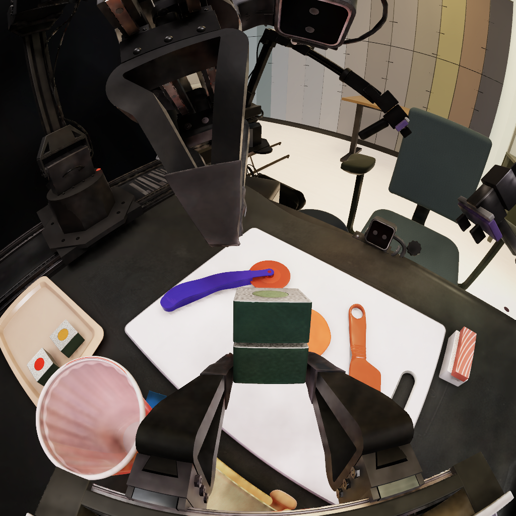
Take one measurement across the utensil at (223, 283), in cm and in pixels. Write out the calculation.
Real size ≈ 18.1 cm
Opposite edges: (161, 297), (289, 270)
Size in the image = √((289 − 161)² + (297 − 270)²) = 131 px
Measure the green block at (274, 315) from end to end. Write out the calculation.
Real size ≈ 3.6 cm
Opposite edges: (233, 314), (311, 316)
Size in the image = √((311 − 233)² + (316 − 314)²) = 78 px
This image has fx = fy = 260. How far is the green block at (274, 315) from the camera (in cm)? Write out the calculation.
Depth = focal length × real size / size in the image = 260 × 3.6 / 78 = 12.0 cm
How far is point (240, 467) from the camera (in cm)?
19.1
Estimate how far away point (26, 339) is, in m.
0.263
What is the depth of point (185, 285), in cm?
33.4
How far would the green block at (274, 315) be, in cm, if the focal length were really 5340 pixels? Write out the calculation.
Depth = focal length × real size / size in the image = 5340 × 3.6 / 78 = 246.5 cm
